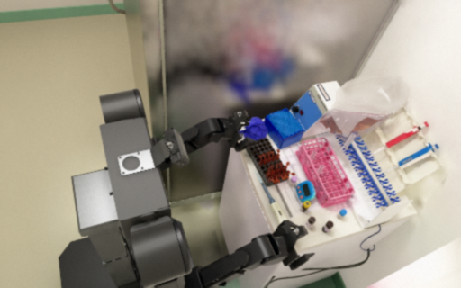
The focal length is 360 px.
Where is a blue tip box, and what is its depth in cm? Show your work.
Location: (293, 139)
Endpoints: (268, 129), (298, 142)
Size in the image = sqrt((298 - 268)^2 + (142 - 129)^2) = 33 px
Actual size ≈ 13.1 cm
Depth = focal length * actual size / size in the image = 360 * 13.1 / 33 = 142.9 cm
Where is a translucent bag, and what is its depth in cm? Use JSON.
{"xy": [365, 103], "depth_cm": 125.9}
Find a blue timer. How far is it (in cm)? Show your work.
Location: (303, 191)
Endpoints: (297, 194), (315, 188)
Size in the image = sqrt((315 - 297)^2 + (194 - 188)^2) = 19 px
Actual size ≈ 6.6 cm
Depth = focal length * actual size / size in the image = 360 * 6.6 / 19 = 125.1 cm
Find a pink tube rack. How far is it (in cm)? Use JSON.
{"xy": [320, 185], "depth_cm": 126.1}
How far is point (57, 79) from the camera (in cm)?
264.3
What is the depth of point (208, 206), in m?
2.220
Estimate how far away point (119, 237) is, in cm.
97.6
